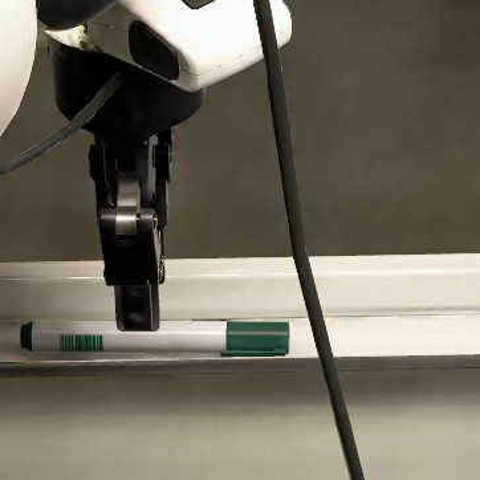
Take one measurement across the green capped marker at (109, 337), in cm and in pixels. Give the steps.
Actual span: about 11.0 cm
Edges: (19, 337), (225, 337)
Span in pixels = 225 - 19 = 206 px
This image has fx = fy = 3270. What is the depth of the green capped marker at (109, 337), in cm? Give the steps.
Depth = focal length * actual span / span in pixels = 3270 * 11.0 / 206 = 174.6 cm
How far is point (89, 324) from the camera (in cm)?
174.8
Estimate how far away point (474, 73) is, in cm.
205.2
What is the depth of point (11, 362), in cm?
171.8
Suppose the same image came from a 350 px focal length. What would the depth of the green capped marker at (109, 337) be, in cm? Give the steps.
Depth = focal length * actual span / span in pixels = 350 * 11.0 / 206 = 18.7 cm
